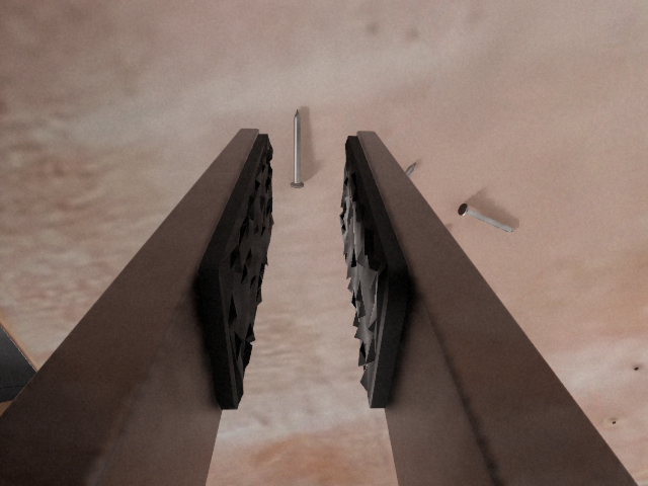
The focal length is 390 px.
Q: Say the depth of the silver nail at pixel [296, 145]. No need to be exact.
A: 12 cm.
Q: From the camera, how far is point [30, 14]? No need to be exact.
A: 10 cm.
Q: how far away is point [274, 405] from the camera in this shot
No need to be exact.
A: 18 cm.
